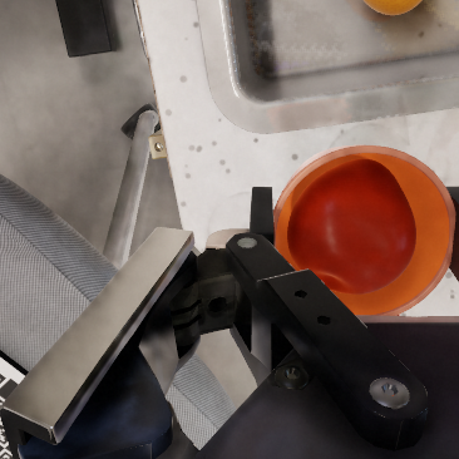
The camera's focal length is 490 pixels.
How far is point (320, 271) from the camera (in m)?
0.156
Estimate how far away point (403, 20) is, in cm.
28.7
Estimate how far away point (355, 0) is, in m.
0.284
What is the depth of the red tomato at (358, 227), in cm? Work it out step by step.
Actual size ~ 4.2 cm
Opposite edges: (293, 260), (408, 202)
Apparent size = sqrt((408 - 293)**2 + (260 - 202)**2) = 129 px
Distance = focal length * actual size / apparent size = 490 * 4.2 / 129 = 16.0 cm
